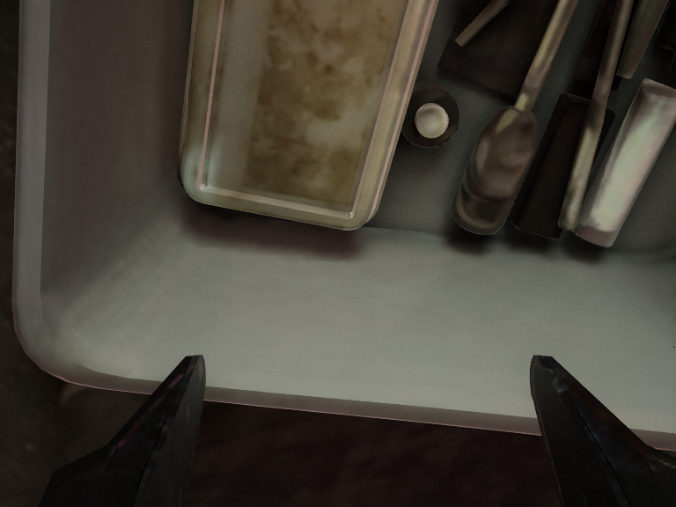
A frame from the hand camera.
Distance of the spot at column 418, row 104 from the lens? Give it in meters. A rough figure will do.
0.22
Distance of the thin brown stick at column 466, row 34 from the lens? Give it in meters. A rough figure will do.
0.22
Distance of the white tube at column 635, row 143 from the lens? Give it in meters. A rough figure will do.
0.23
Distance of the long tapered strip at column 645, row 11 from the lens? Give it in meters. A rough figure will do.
0.21
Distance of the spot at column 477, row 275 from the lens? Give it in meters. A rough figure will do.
0.23
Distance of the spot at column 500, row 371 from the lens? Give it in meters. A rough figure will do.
0.18
